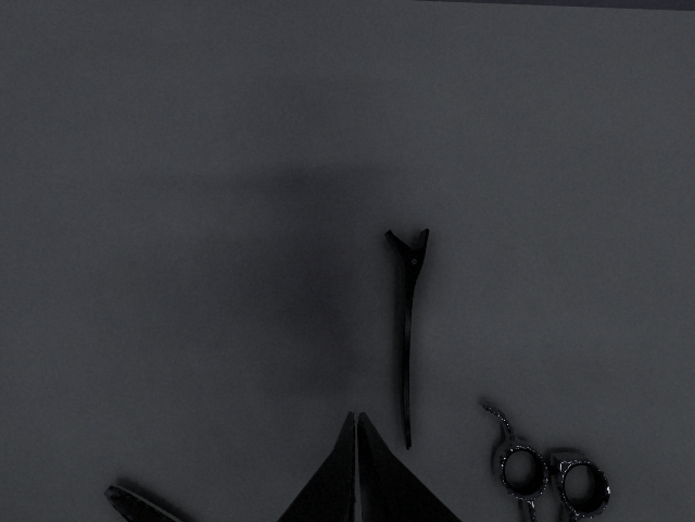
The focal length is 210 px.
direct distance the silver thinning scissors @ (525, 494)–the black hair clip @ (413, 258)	13.0 cm
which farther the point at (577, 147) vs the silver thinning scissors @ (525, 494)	the point at (577, 147)
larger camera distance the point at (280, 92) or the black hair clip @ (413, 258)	the point at (280, 92)
